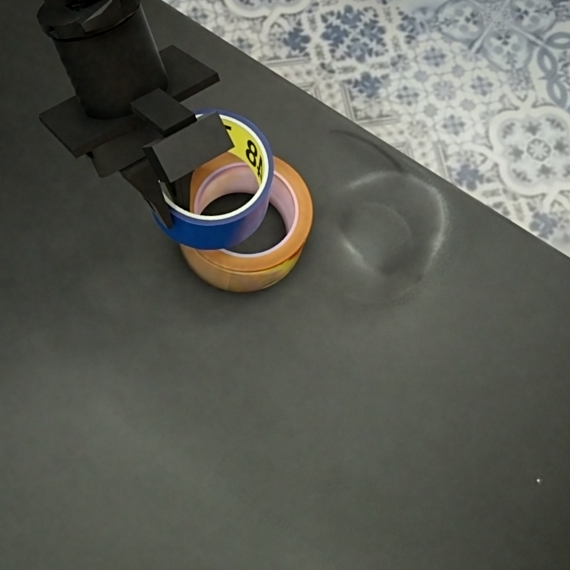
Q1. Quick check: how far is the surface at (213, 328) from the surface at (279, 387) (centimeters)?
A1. 6.9 cm

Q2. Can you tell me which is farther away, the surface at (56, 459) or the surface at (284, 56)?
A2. the surface at (284, 56)

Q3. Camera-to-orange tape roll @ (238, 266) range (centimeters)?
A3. 68.9 cm

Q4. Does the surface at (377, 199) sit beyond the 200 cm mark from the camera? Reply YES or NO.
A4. NO

